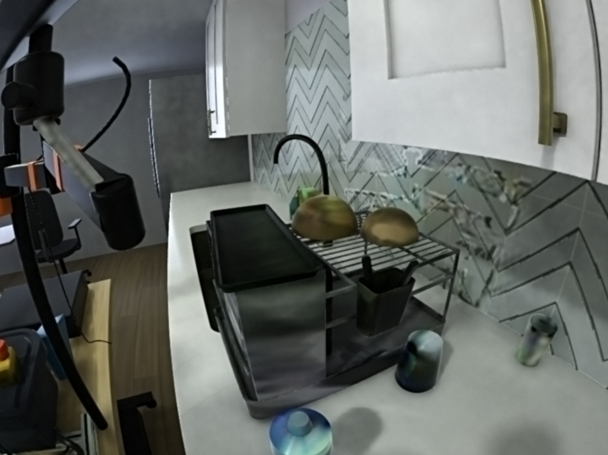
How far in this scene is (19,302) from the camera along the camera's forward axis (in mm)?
710

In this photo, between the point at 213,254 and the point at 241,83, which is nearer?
the point at 213,254

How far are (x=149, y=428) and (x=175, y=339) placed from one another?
1.118 metres

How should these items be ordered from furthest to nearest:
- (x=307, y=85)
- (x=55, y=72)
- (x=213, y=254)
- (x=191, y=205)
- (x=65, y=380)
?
(x=191, y=205)
(x=307, y=85)
(x=65, y=380)
(x=213, y=254)
(x=55, y=72)

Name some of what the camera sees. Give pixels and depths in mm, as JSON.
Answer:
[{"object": "cabinet door", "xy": [218, 77], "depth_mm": 1378}, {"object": "tray", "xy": [237, 249], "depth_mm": 382}, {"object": "cutlery cup", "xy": [389, 306], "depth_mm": 326}, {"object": "bowl", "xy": [395, 231], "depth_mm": 452}, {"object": "dish rack", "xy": [275, 361], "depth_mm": 334}]

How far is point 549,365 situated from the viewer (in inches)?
14.31

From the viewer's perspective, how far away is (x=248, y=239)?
0.413 meters

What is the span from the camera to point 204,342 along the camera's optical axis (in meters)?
0.527

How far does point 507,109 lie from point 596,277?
1.316 ft

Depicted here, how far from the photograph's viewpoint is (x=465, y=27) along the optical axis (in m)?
0.193

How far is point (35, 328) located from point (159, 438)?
33.14 inches

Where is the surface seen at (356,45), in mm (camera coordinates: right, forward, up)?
(69, 331, 245)

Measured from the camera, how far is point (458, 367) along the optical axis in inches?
16.58

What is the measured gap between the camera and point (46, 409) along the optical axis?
0.374 metres

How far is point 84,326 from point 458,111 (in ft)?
3.872

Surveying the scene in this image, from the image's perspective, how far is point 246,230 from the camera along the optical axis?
44.9cm

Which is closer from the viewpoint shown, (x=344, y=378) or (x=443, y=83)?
(x=443, y=83)

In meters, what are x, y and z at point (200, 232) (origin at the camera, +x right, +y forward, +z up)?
(-0.465, 1.253, -0.024)
